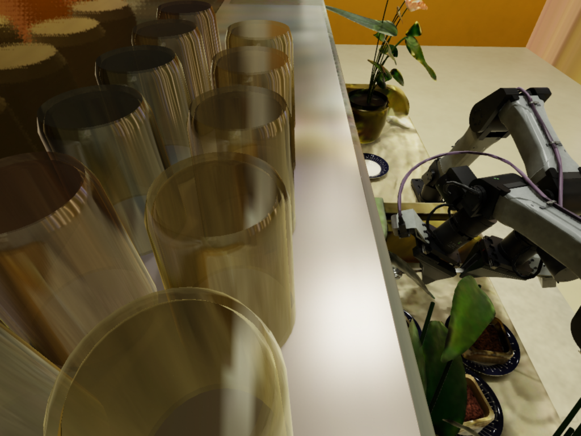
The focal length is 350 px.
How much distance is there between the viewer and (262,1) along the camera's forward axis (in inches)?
29.28

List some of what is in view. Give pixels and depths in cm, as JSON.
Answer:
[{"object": "potted plant", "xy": [369, 112], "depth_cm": 124.1}]

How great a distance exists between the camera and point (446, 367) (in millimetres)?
293

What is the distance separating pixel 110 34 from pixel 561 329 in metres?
2.063

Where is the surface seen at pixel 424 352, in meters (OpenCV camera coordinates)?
(0.124, 0.124, 0.320)

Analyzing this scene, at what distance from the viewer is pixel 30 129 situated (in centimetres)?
19.8

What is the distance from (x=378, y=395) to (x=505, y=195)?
1.608 feet

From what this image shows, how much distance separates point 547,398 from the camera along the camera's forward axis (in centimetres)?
67.6

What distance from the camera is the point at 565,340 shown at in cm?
158.3

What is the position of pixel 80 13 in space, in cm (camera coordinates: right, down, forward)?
(-14.7, -14.3, 24.3)

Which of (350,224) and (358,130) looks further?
(358,130)

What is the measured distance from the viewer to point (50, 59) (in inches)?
8.41

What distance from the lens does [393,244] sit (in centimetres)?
87.3

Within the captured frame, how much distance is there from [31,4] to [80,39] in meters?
0.047

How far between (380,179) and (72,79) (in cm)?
105.3

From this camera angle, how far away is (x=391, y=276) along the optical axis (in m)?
0.218

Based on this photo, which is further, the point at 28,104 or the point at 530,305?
the point at 530,305

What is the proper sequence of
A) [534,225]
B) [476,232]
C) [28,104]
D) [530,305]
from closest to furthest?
1. [28,104]
2. [534,225]
3. [476,232]
4. [530,305]
